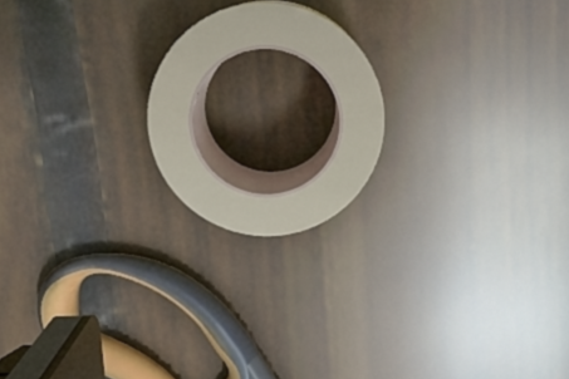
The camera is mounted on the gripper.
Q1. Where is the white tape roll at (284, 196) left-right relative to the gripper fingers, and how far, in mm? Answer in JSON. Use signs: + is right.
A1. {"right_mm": -13}

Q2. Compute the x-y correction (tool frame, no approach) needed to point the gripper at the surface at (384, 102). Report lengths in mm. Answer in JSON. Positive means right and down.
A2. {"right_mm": 16, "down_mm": -30}

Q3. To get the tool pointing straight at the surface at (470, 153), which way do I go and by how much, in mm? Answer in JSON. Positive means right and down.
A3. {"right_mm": 42, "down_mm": -15}

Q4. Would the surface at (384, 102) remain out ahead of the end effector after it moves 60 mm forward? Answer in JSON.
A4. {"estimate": true}

